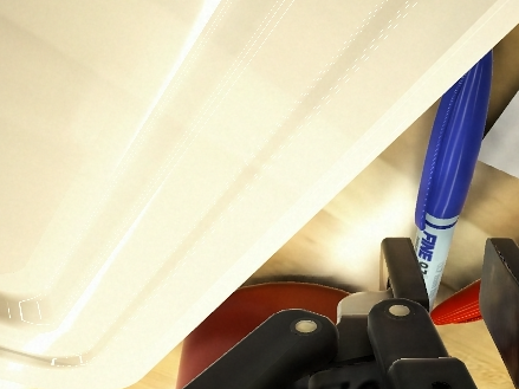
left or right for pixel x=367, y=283 left
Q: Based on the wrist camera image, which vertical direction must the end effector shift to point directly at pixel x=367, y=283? down
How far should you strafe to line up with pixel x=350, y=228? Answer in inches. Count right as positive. -0.9
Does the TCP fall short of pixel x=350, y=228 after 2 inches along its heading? no
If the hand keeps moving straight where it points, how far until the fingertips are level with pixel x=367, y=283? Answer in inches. 1.7
